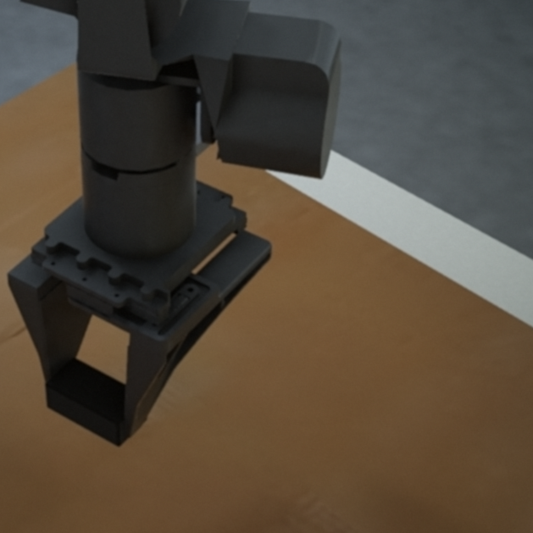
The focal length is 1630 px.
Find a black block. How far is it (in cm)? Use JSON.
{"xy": [79, 391], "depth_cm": 86.5}
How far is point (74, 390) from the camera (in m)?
0.867
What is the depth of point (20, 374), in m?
1.000
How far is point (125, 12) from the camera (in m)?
0.707
